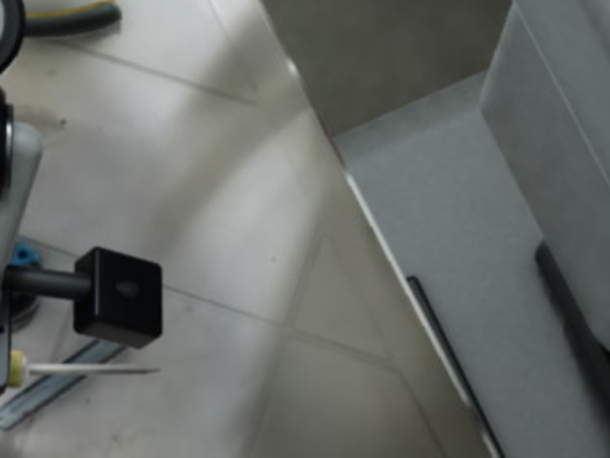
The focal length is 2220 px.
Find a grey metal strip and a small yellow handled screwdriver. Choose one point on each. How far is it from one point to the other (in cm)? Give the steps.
Grey metal strip: pixel (59, 384), depth ≈ 125.3 cm
Small yellow handled screwdriver: pixel (133, 367), depth ≈ 119.0 cm
Gap in the image plane ≈ 4.5 cm
Depth gap = 125.3 - 119.0 = 6.3 cm
Straight-line distance = √(gap in the image plane² + depth gap²) = √(4.5² + 6.3²) = 7.7 cm
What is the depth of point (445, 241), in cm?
177.5
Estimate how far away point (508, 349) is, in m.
1.75
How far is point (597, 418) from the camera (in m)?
1.73
